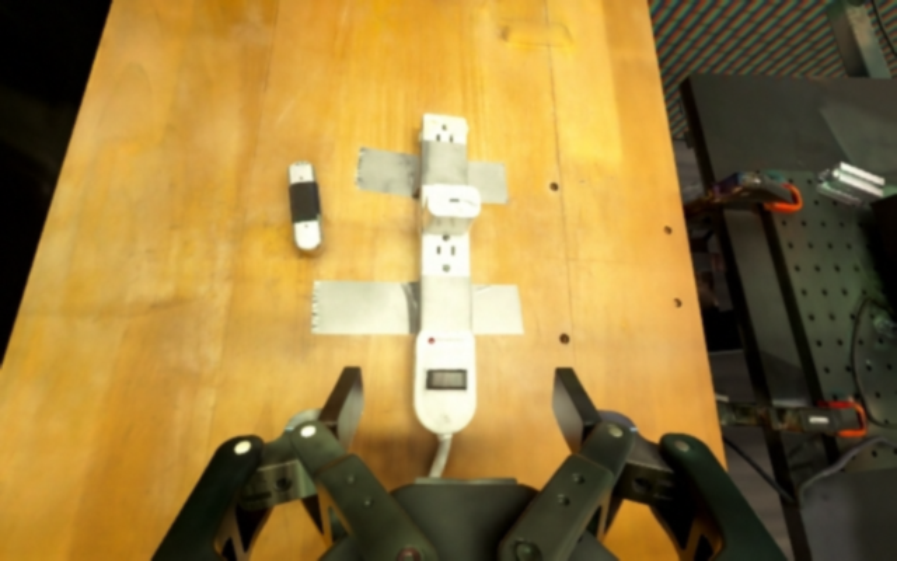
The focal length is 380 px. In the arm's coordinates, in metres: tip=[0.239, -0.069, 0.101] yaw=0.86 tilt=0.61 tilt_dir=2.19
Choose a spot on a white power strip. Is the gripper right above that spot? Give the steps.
White power strip: pixel (459, 355)
Spot straight below the gripper: (428, 375)
Gap right in the image ~ 0.025 m
Gap up in the image ~ 0.016 m
Image right, in the arm's axes = (cos(yaw), sin(yaw)) = (cos(0.86), sin(0.86)) = (0.652, 0.758)
Image up, in the arm's axes = (-sin(yaw), cos(yaw)) = (-0.758, 0.652)
Move = gap right * image right + gap up * image up = 0.025 * (0.652, 0.758) + 0.016 * (-0.758, 0.652) = (0.004, 0.029) m
Target = tip + move = (0.239, -0.069) + (0.004, 0.029) = (0.243, -0.040) m
Length of the move = sqrt(0.004**2 + 0.029**2) = 0.029 m
Lined up (within 0.02 m)? 0.029 >= 0.02, so no
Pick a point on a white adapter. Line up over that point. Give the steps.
White adapter: pixel (450, 213)
Spot straight below the gripper: (428, 375)
Gap right in the image ~ 0.011 m
Gap up in the image ~ 0.122 m
Image right, in the arm's axes = (cos(yaw), sin(yaw)) = (cos(0.86), sin(0.86)) = (0.652, 0.758)
Image up, in the arm's axes = (-sin(yaw), cos(yaw)) = (-0.758, 0.652)
Move = gap right * image right + gap up * image up = 0.011 * (0.652, 0.758) + 0.122 * (-0.758, 0.652) = (-0.085, 0.088) m
Target = tip + move = (0.239, -0.069) + (-0.085, 0.088) = (0.154, 0.019) m
Length of the move = sqrt((-0.085)**2 + 0.088**2) = 0.122 m
Lined up already (within 0.02 m)? 0.122 >= 0.02, so no
